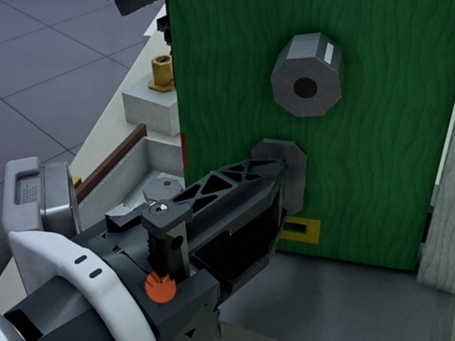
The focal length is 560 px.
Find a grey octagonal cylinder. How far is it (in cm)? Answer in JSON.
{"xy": [297, 68], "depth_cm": 22.7}
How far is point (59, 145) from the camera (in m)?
1.843
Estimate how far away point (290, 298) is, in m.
0.302
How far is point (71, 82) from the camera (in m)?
2.197
